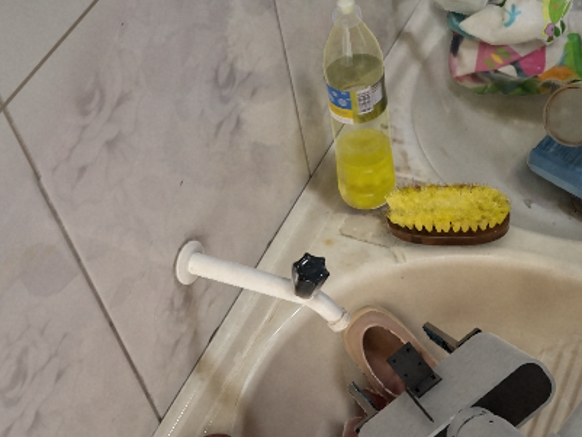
Q: dist the white tap at pixel (186, 262) to the yellow scrub brush at pixel (491, 212)?
(A) 12.1 centimetres
(B) 32.5 centimetres
(C) 19.8 centimetres
A: B
Q: For the yellow scrub brush at pixel (491, 212) and the white tap at pixel (186, 262), whose distance to the camera is larger?
(A) the yellow scrub brush
(B) the white tap
A: A
Q: Depth difference? point (472, 141) vs. point (266, 402).
(A) 30.9 centimetres
(B) 148.7 centimetres
(C) 52.1 centimetres
(D) 88.0 centimetres
A: A
Q: Let me know the depth of the yellow dish soap bottle at pixel (349, 111).
(A) 57.6 centimetres
(B) 97.3 centimetres
(C) 34.1 centimetres
A: B
Q: Depth reading at point (288, 37)?
(A) 94.7 centimetres
(B) 16.2 centimetres
(C) 52.6 centimetres
(D) 29.2 centimetres
A: A
